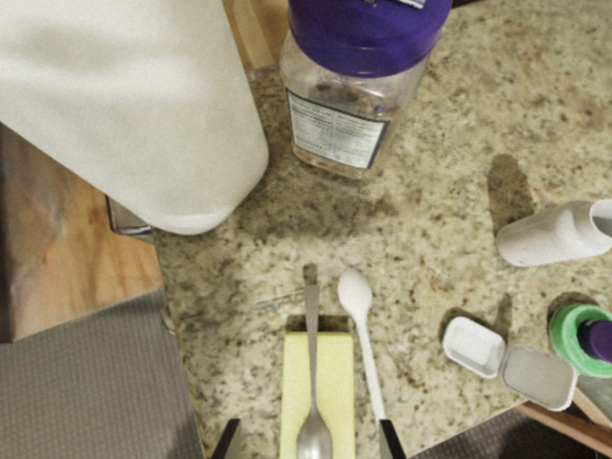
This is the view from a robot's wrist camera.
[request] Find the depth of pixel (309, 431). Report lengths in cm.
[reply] 23.7
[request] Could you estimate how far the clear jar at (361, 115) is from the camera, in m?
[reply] 0.215
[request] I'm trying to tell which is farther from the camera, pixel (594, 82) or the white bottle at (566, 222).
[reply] pixel (594, 82)
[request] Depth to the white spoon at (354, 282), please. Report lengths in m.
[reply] 0.286
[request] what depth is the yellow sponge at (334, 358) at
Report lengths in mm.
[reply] 257
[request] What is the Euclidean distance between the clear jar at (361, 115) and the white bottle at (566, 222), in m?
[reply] 0.197
